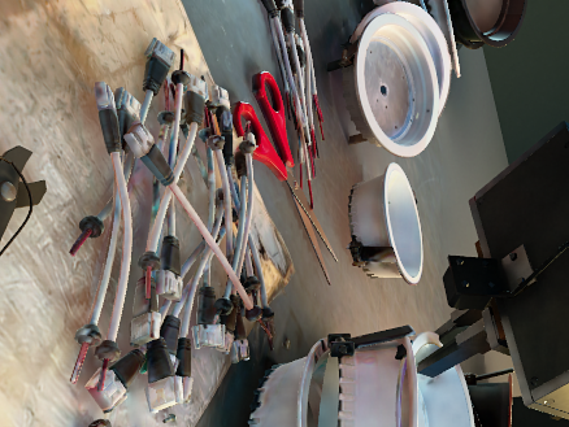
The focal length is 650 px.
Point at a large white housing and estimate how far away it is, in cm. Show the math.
Location: (395, 113)
Opposite edges: (368, 22), (406, 156)
Apparent size = sqrt((406 - 368)^2 + (156 - 22)^2) = 139 px
Actual size ≈ 13.7 cm
Distance = focal length * actual size / apparent size = 650 * 13.7 / 139 = 64.1 cm
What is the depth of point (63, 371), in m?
0.27
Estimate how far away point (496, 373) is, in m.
0.55
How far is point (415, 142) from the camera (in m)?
0.69
